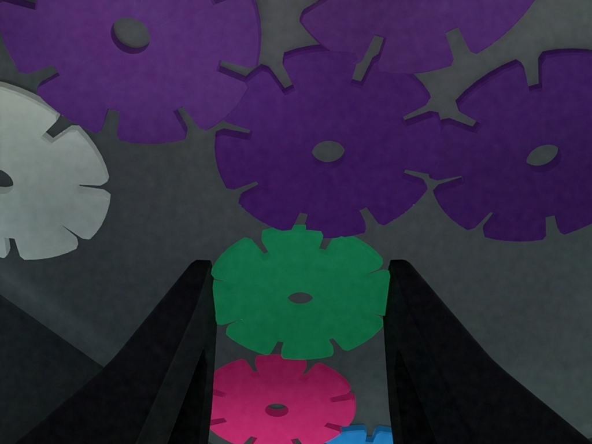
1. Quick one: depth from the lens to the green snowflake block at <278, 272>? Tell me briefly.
Estimated at 10.9 cm.
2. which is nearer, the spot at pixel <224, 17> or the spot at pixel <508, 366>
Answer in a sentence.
The spot at pixel <224, 17> is the nearer one.
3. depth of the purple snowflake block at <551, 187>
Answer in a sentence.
It's about 9.7 cm away.
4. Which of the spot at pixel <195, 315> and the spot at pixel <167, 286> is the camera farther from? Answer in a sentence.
It would be the spot at pixel <167, 286>.
